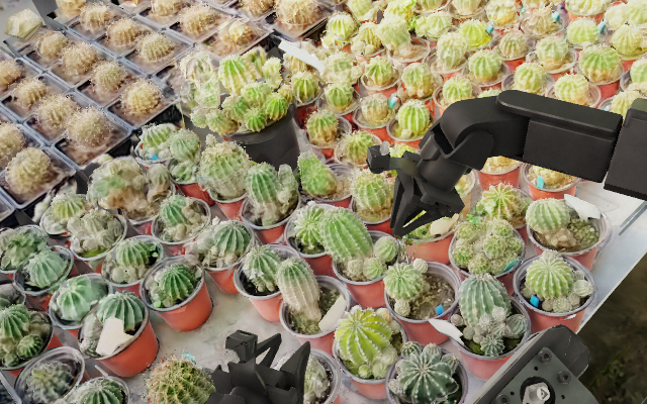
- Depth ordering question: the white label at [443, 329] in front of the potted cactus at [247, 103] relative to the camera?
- Yep
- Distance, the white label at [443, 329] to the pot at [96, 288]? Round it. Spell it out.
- Two feet
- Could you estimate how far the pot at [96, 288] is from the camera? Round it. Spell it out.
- Four feet
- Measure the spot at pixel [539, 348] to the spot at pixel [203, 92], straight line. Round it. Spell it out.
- Four feet
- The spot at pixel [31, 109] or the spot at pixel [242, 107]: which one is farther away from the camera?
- The spot at pixel [31, 109]
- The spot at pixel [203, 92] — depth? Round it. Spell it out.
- Five feet
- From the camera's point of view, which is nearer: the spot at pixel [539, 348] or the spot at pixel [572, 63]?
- The spot at pixel [539, 348]
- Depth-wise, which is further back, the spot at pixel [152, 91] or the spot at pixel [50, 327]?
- The spot at pixel [152, 91]
